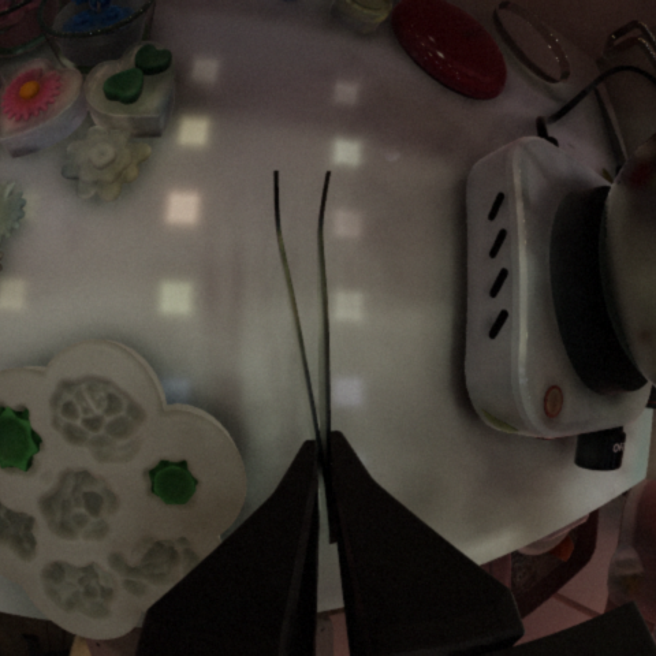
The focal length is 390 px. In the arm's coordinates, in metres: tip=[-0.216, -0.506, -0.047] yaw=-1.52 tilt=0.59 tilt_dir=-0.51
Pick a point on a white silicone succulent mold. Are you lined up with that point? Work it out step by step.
White silicone succulent mold: at (100, 406)
Going straight down, the gripper lands at: (284, 422)
Error right in the picture ≈ -0.071 m
Error up in the picture ≈ 0.014 m
Picture right, in the arm's axes = (cos(yaw), sin(yaw)) = (cos(-1.52), sin(-1.52)) = (0.051, -0.999)
Picture up, in the arm's axes = (-sin(yaw), cos(yaw)) = (0.999, 0.051)
Move = error right × picture right + error up × picture up = -0.071 × (0.051, -0.999) + 0.014 × (0.999, 0.051) = (0.010, 0.072) m
Target = tip + move = (-0.216, -0.506) + (0.010, 0.072) = (-0.206, -0.434) m
Length of the move = √(0.010² + 0.072²) = 0.073 m
Lined up (within 0.02 m)? 0.073 ≥ 0.02, so no
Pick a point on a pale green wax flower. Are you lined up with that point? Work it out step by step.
Pale green wax flower: at (3, 213)
Going straight down, the gripper lands at: (284, 422)
Error right in the picture ≈ -0.125 m
Error up in the picture ≈ 0.091 m
Picture right, in the arm's axes = (cos(yaw), sin(yaw)) = (cos(-1.52), sin(-1.52)) = (0.051, -0.999)
Picture up, in the arm's axes = (-sin(yaw), cos(yaw)) = (0.999, 0.051)
Move = error right × picture right + error up × picture up = -0.125 × (0.051, -0.999) + 0.091 × (0.999, 0.051) = (0.085, 0.130) m
Target = tip + move = (-0.216, -0.506) + (0.085, 0.130) = (-0.131, -0.376) m
Length of the move = √(0.085² + 0.130²) = 0.155 m
Lined up (within 0.02 m)? 0.155 ≥ 0.02, so no
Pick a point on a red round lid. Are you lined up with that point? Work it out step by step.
Red round lid: at (442, 45)
Going straight down, the gripper lands at: (284, 422)
Error right in the picture ≈ 0.103 m
Error up in the picture ≈ 0.218 m
Picture right, in the arm's axes = (cos(yaw), sin(yaw)) = (cos(-1.52), sin(-1.52)) = (0.051, -0.999)
Picture up, in the arm's axes = (-sin(yaw), cos(yaw)) = (0.999, 0.051)
Move = error right × picture right + error up × picture up = 0.103 × (0.051, -0.999) + 0.218 × (0.999, 0.051) = (0.223, -0.092) m
Target = tip + move = (-0.216, -0.506) + (0.223, -0.092) = (0.007, -0.598) m
Length of the move = √(0.223² + (-0.092)²) = 0.241 m
Lined up (within 0.02 m)? 0.241 ≥ 0.02, so no
